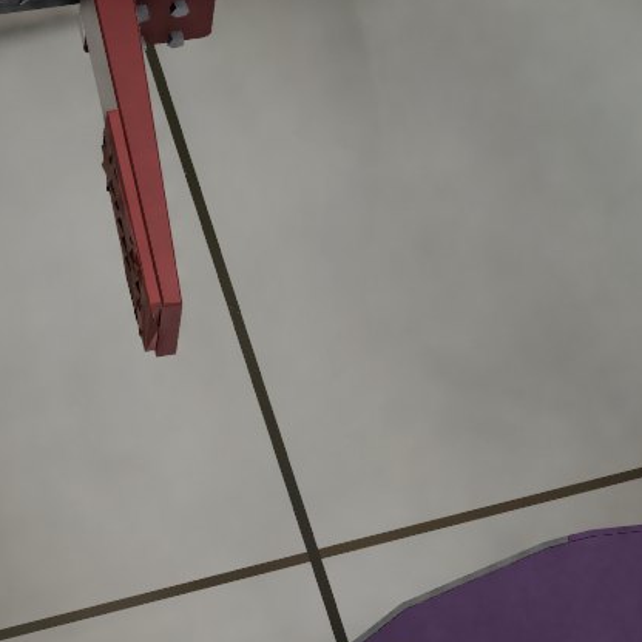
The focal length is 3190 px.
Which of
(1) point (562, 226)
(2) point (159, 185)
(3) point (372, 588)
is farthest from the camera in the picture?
(1) point (562, 226)

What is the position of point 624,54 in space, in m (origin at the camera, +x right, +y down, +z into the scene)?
(0.180, -0.158, 1.897)

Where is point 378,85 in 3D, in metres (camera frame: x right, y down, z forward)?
(0.034, -0.138, 1.873)

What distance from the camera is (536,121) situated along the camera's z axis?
1.871m

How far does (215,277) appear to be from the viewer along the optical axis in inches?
71.17

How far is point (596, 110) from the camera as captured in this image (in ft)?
6.161

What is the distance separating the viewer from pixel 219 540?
1.736 metres

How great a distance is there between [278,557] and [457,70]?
0.331 metres

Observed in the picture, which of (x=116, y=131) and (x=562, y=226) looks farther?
(x=562, y=226)

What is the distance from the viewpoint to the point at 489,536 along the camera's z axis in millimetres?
1750

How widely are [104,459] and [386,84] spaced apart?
294 mm

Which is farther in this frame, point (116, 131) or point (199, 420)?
point (199, 420)

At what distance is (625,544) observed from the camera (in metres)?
1.404

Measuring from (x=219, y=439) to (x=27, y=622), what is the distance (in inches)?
5.95

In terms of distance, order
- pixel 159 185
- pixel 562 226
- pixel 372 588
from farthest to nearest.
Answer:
pixel 562 226 > pixel 372 588 > pixel 159 185

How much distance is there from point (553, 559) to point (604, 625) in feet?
0.122

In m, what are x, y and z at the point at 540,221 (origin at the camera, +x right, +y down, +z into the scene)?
(0.127, -0.057, 1.841)

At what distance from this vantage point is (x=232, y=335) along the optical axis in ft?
5.879

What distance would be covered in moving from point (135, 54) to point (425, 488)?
45.33 inches

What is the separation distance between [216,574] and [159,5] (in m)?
1.100

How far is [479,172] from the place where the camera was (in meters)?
1.853

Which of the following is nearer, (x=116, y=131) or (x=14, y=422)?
(x=116, y=131)

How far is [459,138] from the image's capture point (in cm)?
186.2
